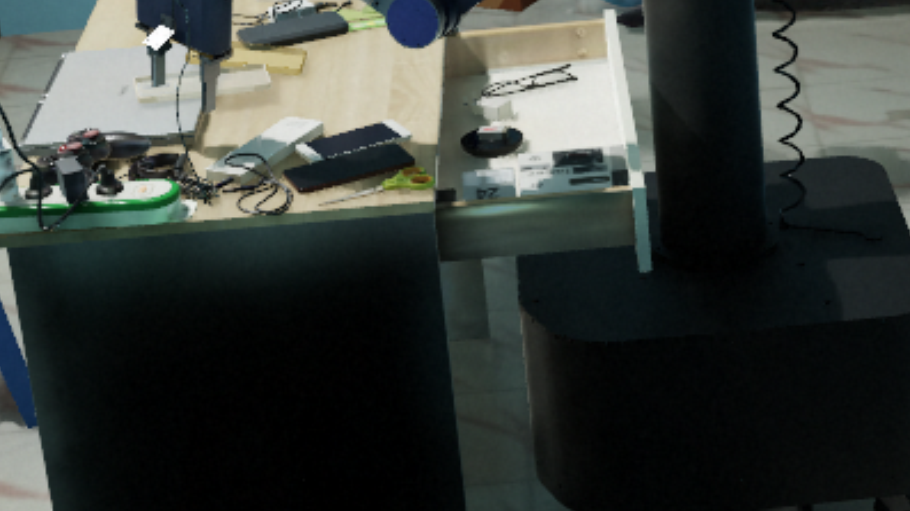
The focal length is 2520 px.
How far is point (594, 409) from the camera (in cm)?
351.3
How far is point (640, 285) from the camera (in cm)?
362.7
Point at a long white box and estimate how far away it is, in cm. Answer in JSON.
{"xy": [287, 131], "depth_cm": 334.6}
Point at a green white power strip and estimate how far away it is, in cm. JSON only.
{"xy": [143, 202], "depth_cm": 312.1}
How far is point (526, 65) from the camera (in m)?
3.78
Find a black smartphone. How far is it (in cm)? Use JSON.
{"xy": [365, 161], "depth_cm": 324.1}
